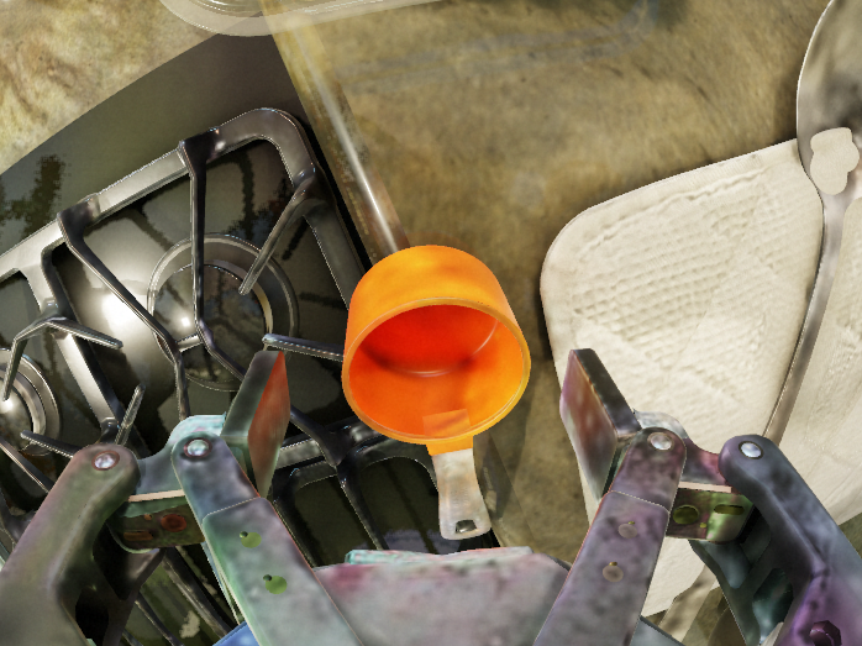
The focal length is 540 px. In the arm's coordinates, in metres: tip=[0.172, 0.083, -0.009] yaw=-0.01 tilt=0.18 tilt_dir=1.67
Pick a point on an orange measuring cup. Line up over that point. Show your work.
Orange measuring cup: at (432, 330)
Where the gripper would land: (422, 329)
Error right in the image ≈ 0.004 m
Error up in the image ≈ -0.001 m
Image right, in the arm's axes = (cos(yaw), sin(yaw)) = (cos(-0.01), sin(-0.01)) = (1.000, -0.010)
Image up, in the arm's axes = (-sin(yaw), cos(yaw)) = (0.010, 1.000)
Move = error right × image right + error up × image up = 0.004 × (1.000, -0.010) + (-0.001) × (0.010, 1.000) = (0.004, -0.001) m
Target = tip + move = (0.172, 0.083) + (0.004, -0.001) = (0.176, 0.082) m
Length of the move = √(0.004² + (-0.001)²) = 0.004 m
Already lined up (within 0.02 m)? 0.004 < 0.02, so yes
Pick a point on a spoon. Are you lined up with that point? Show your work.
Spoon: at (837, 78)
Where the gripper would land: (422, 329)
Error right in the image ≈ 0.158 m
Error up in the image ≈ 0.098 m
Image right, in the arm's axes = (cos(yaw), sin(yaw)) = (cos(-0.01), sin(-0.01)) = (1.000, -0.010)
Image up, in the arm's axes = (-sin(yaw), cos(yaw)) = (0.010, 1.000)
Move = error right × image right + error up × image up = 0.158 × (1.000, -0.010) + 0.098 × (0.010, 1.000) = (0.159, 0.096) m
Target = tip + move = (0.172, 0.083) + (0.159, 0.096) = (0.331, 0.179) m
Length of the move = √(0.159² + 0.096²) = 0.186 m
Lined up (within 0.02 m)? 0.186 ≥ 0.02, so no
